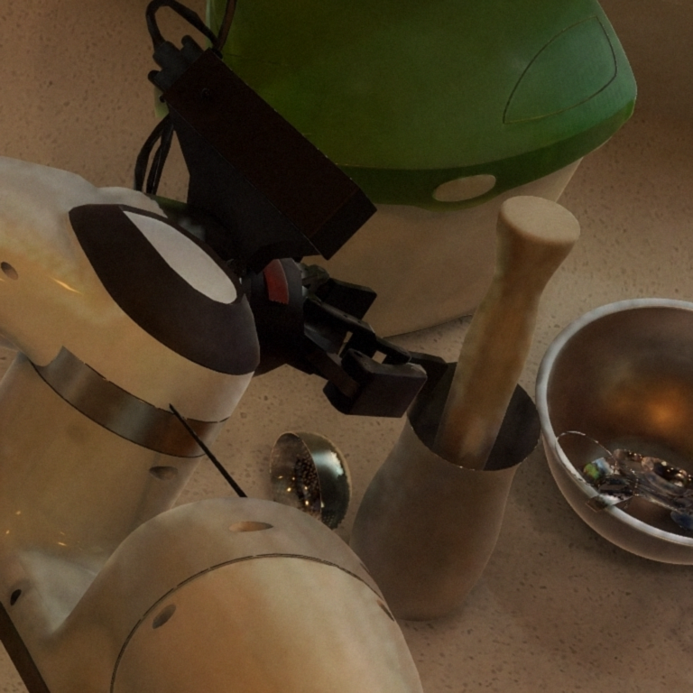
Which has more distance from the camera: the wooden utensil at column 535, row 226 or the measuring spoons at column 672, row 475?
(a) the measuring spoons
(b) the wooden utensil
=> (a) the measuring spoons
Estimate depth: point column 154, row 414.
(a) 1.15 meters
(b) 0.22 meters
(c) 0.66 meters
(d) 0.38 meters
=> (a) 1.15 meters
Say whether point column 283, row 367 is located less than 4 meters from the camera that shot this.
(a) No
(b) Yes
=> (b) Yes
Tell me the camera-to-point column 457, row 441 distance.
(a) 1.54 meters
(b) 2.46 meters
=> (a) 1.54 meters
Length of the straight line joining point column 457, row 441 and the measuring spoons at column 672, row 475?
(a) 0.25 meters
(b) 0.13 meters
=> (a) 0.25 meters
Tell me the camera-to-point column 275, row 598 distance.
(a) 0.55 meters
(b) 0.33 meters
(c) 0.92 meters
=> (c) 0.92 meters
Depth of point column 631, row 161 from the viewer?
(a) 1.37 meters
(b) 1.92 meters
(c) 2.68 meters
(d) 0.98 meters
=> (b) 1.92 meters
